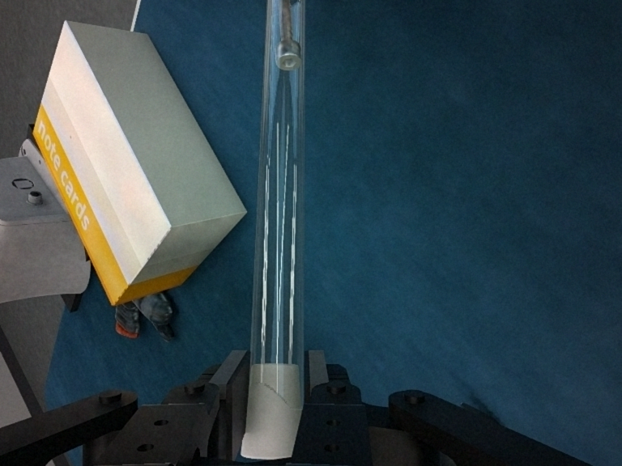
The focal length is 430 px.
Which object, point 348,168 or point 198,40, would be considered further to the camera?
point 198,40

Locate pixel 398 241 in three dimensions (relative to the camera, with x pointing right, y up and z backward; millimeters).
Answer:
(53, -5, -262)

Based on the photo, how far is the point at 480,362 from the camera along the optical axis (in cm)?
24.3

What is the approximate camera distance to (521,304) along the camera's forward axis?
0.223 meters

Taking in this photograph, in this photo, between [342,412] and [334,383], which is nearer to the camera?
[342,412]

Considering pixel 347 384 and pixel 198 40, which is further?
pixel 198 40

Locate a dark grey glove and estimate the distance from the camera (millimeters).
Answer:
(126, 317), 482 millimeters

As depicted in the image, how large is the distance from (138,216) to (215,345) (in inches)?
6.13

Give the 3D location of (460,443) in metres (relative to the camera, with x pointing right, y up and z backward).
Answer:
(0.028, -0.039, -0.081)

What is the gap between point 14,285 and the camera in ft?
1.643

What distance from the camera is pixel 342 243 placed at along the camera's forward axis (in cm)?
29.0

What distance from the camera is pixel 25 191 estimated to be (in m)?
0.536

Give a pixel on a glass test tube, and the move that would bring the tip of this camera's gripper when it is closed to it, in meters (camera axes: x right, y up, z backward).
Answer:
(279, 120), offset (-0.001, 0.095, -0.027)

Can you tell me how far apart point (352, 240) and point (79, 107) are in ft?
0.801

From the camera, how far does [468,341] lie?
24.5 centimetres

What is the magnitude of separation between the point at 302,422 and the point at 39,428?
53 millimetres

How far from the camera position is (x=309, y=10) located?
0.891ft

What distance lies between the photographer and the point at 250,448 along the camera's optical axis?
130 mm

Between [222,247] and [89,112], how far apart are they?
0.149 m
